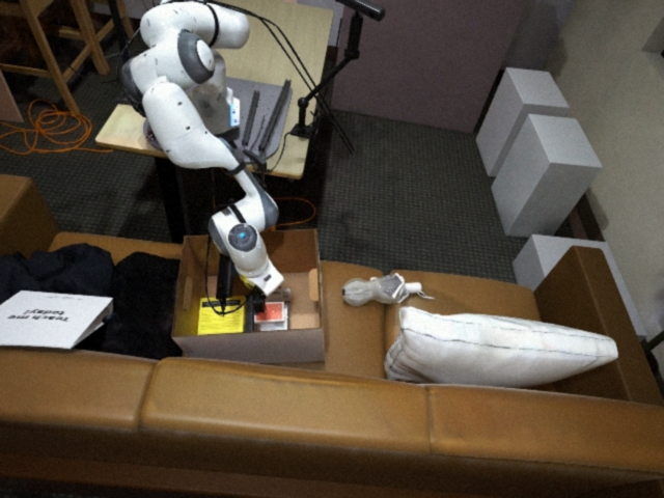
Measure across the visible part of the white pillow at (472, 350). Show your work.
True size ≈ 53.5 cm
Opposite edges: (394, 342), (604, 364)
Apparent size = sqrt((604 - 394)^2 + (364 - 342)^2) = 211 px
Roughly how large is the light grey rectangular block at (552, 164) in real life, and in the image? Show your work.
True size ≈ 66.1 cm
Opposite edges: (515, 236), (576, 119)
Apparent size = sqrt((576 - 515)^2 + (236 - 119)^2) = 132 px
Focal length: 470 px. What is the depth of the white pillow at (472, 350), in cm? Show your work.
Depth = focal length * true size / apparent size = 470 * 53.5 / 211 = 119.2 cm
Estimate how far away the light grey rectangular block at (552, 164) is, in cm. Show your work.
Depth = focal length * true size / apparent size = 470 * 66.1 / 132 = 235.4 cm
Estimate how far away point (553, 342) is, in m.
1.192
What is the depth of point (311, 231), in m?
1.382
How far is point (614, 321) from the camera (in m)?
1.407
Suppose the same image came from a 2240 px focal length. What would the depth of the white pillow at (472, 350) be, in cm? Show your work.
Depth = focal length * true size / apparent size = 2240 * 53.5 / 211 = 568.0 cm
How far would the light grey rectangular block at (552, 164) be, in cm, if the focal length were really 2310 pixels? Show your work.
Depth = focal length * true size / apparent size = 2310 * 66.1 / 132 = 1156.8 cm
